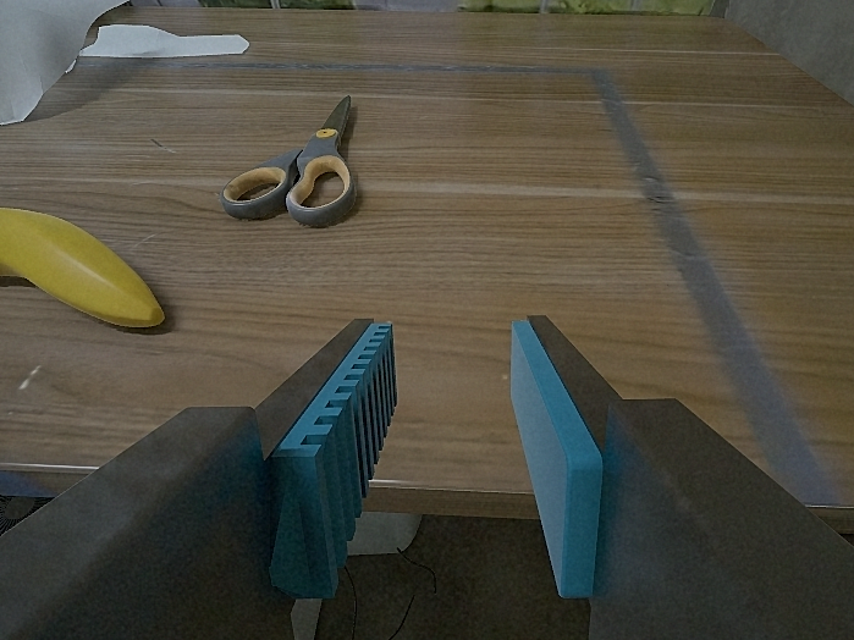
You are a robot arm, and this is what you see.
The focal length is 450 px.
The separation between the fingertips and the yellow toy banana at (87, 283) measures 20.9 cm.
To be in line with the spot at pixel (219, 189), the fingertips should slide 16.5 cm left.
Horizontally, the spot at pixel (439, 220) is offset from the gripper to the left.
The gripper's remaining advance to be level with the spot at pixel (770, 252) is 18.7 cm.
For the fingertips to be even with the spot at pixel (219, 189), the arm must advance 24.9 cm.
